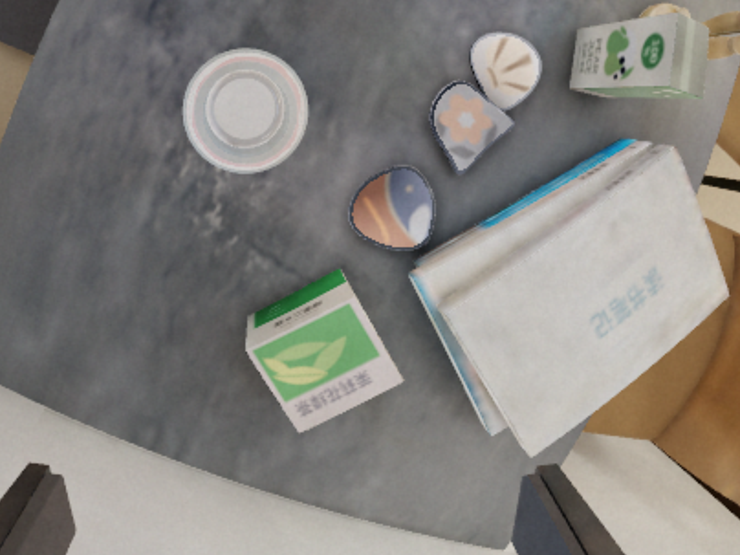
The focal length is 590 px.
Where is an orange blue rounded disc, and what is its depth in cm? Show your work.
Location: (409, 200)
Edge pixels: (348, 207), (435, 207)
Size in pixels = 435 − 348 = 87 px
Real size ≈ 7.0 cm
Depth = focal length × real size / size in pixels = 590 × 7.0 / 87 = 47.5 cm
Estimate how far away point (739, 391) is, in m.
0.76
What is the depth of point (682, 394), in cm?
83.7
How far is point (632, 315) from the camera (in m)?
0.41
